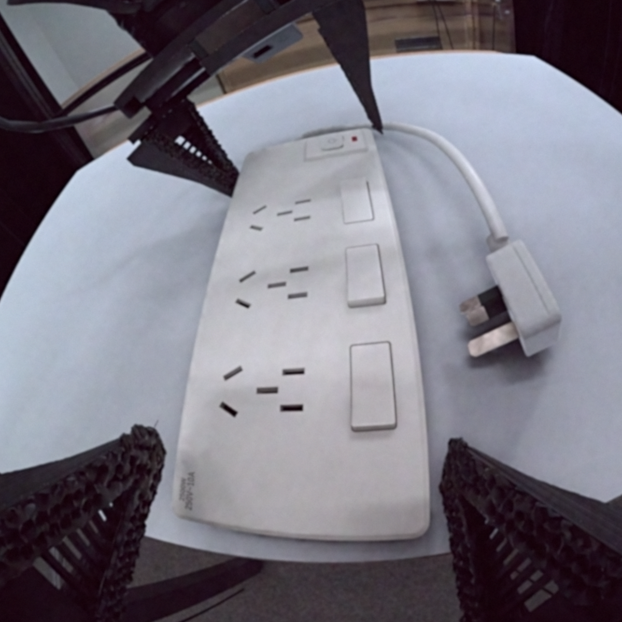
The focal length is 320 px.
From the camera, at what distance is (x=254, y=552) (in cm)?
9.8

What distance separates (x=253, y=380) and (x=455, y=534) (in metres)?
0.09

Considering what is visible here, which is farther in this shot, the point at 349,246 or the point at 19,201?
the point at 19,201

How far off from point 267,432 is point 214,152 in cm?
16.7

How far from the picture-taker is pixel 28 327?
22.0cm

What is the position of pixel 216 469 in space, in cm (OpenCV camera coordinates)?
(-3.1, 5.3, 9.3)

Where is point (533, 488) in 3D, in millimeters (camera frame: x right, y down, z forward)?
(49, 38, 49)

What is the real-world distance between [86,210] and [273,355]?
1.163 ft

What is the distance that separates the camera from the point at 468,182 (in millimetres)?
124

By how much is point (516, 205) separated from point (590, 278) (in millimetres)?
62

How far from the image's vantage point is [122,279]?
0.20 m

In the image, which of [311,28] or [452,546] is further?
[311,28]

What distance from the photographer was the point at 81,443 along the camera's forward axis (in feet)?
0.46

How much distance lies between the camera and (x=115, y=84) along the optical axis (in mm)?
1002

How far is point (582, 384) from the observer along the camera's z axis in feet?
0.32

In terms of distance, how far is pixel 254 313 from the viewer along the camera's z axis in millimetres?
122

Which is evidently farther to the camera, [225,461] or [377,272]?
[377,272]

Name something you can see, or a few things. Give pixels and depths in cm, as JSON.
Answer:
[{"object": "white power cord", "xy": [473, 177], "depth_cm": 12.1}, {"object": "white power strip", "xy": [280, 407], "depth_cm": 10.0}]
